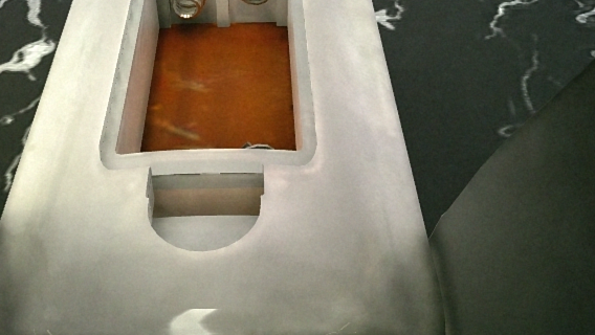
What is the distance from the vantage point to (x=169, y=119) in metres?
0.11

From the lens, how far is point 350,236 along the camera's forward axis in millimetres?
76

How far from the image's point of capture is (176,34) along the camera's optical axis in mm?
125

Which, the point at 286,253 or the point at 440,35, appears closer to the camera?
the point at 286,253

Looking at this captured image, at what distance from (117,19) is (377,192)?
4.6 cm

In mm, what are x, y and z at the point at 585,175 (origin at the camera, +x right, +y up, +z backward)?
(16, 0, -41)

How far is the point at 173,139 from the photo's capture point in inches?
4.14

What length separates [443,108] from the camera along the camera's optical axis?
0.22 m

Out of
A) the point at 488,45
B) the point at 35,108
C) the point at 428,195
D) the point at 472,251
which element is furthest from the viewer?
the point at 488,45

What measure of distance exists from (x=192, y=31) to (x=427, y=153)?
0.09m

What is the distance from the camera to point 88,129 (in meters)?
0.09

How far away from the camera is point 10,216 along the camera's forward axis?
8.5 centimetres

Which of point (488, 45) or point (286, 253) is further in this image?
point (488, 45)

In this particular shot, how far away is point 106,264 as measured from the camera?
0.07 m

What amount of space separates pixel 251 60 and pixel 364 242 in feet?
0.17

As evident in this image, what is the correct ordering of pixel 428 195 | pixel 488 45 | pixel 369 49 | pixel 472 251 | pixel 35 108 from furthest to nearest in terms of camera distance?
pixel 488 45 → pixel 35 108 → pixel 428 195 → pixel 369 49 → pixel 472 251

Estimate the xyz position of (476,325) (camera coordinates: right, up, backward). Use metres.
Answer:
(0.016, -0.014, -0.067)

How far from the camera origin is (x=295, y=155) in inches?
3.36

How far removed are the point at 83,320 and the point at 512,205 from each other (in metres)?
0.04

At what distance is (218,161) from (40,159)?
2.4 centimetres

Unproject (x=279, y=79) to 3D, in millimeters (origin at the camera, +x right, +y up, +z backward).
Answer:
(-3, 14, -116)

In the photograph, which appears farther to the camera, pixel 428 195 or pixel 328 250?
pixel 428 195
